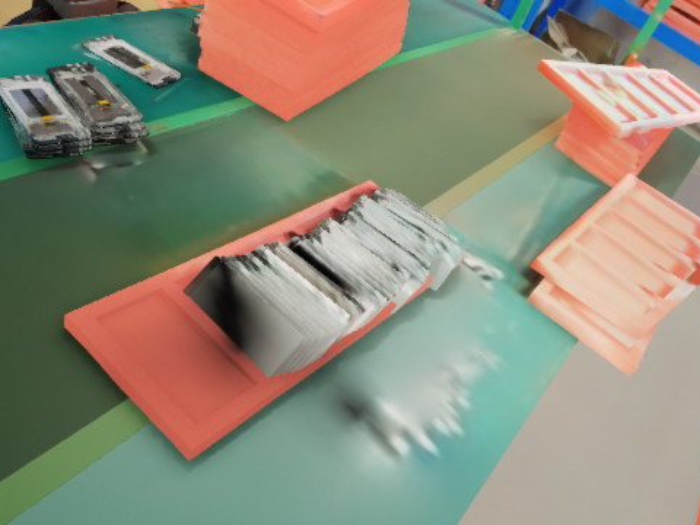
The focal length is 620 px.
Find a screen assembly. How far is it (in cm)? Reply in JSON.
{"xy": [137, 66], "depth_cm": 109.6}
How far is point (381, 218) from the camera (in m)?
0.962
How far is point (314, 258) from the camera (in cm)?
84.0
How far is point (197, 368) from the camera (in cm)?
70.2
